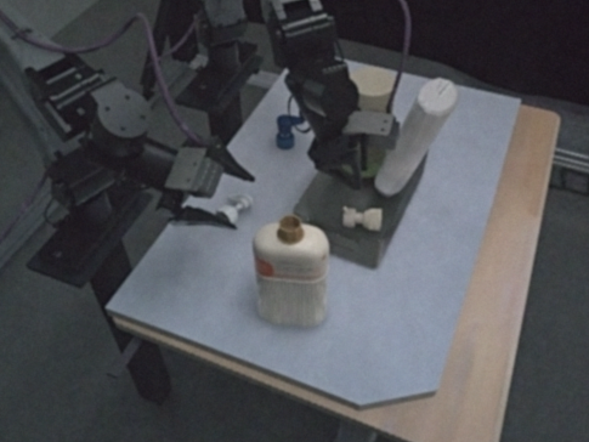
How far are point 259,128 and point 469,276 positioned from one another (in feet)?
1.654

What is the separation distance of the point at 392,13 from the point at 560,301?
127.4cm

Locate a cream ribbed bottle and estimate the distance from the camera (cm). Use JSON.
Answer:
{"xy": [284, 250], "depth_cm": 75.7}

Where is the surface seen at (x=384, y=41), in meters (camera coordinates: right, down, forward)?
(0.362, -0.722, 2.407)

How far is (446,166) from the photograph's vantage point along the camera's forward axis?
1110 mm

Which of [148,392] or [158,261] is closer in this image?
[158,261]

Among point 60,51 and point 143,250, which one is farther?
point 143,250

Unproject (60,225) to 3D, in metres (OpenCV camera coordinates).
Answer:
(-0.375, 0.007, 0.957)

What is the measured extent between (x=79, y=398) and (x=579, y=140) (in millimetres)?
1763

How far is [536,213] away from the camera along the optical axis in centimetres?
105.9

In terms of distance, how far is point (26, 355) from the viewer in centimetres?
151.8

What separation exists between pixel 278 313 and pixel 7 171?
4.821 feet

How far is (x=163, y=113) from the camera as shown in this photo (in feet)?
7.111

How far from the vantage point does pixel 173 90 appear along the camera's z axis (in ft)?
7.415

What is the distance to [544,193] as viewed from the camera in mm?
1091

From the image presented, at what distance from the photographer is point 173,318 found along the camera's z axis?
895 millimetres

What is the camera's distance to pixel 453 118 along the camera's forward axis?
1.205 m

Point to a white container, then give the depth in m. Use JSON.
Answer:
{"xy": [430, 106], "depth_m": 0.875}

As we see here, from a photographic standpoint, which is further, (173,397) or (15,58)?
(173,397)
